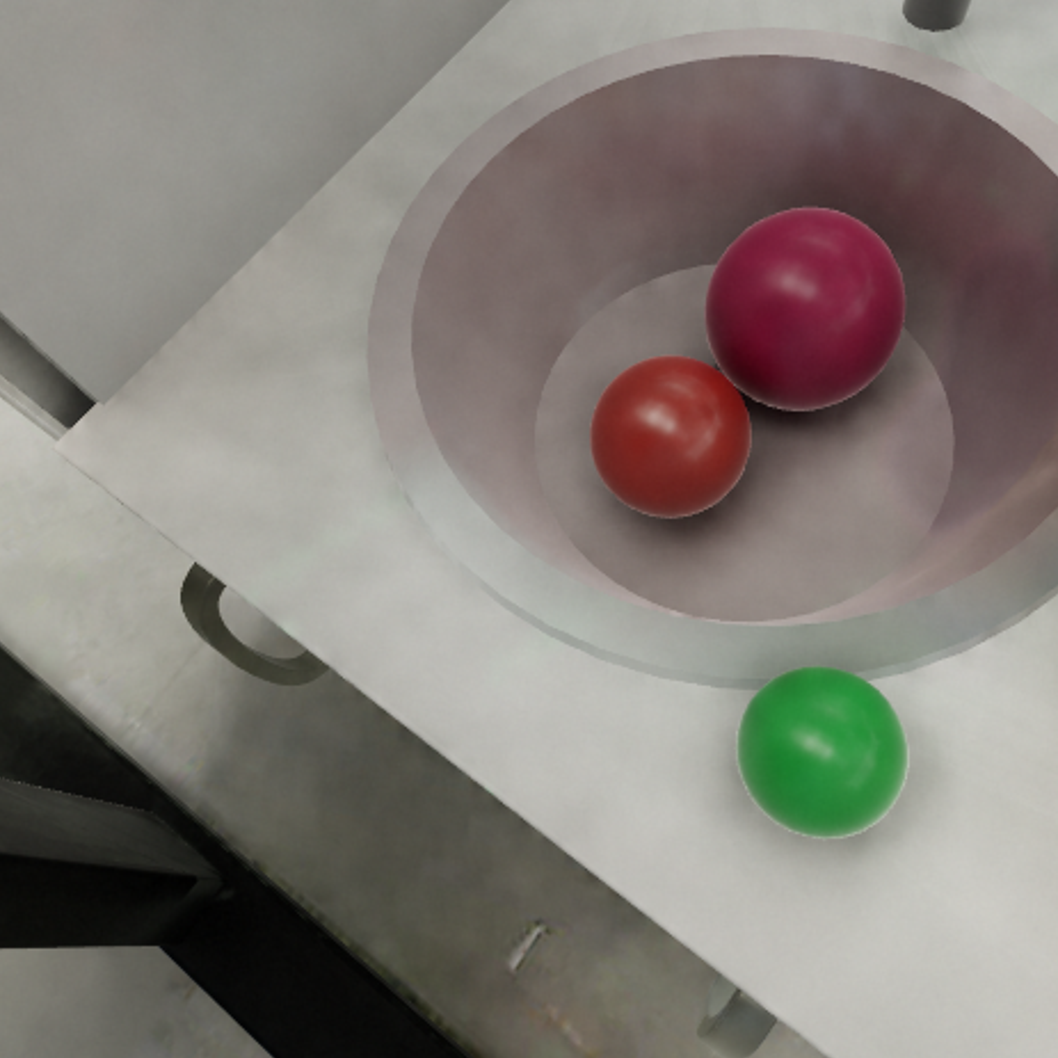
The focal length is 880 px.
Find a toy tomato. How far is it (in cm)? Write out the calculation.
Position in the image: (677, 442)
Opposite edges: (613, 379), (727, 493)
Size in the image = sqrt((727 - 613)^2 + (493 - 379)^2) = 161 px
Physical size ≈ 3.8 cm
Distance from the camera = focal length * physical size / size in the image = 880 * 3.8 / 161 = 20.8 cm
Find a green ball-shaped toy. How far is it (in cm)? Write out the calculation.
Position in the image: (826, 734)
Opposite edges: (759, 690), (885, 815)
Size in the image = sqrt((885 - 759)^2 + (815 - 690)^2) = 177 px
Physical size ≈ 2.7 cm
Distance from the camera = focal length * physical size / size in the image = 880 * 2.7 / 177 = 13.4 cm
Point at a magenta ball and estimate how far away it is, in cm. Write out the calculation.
Position in the image: (775, 332)
Opposite edges: (804, 207), (804, 411)
Size in the image = 411 - 207 = 204 px
Physical size ≈ 4.8 cm
Distance from the camera = focal length * physical size / size in the image = 880 * 4.8 / 204 = 20.7 cm
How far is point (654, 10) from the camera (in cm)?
23.8
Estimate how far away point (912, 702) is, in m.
0.157
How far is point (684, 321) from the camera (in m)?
0.257
